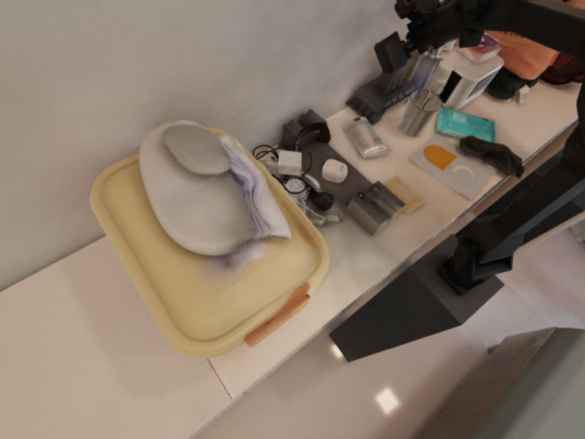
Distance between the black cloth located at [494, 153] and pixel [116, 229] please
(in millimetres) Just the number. 836
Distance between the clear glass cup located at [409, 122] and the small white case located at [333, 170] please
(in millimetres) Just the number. 244
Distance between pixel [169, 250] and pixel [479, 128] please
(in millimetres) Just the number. 839
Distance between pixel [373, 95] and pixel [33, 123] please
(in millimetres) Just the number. 711
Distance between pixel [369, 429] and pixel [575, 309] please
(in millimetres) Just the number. 1207
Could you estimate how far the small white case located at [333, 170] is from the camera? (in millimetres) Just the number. 723
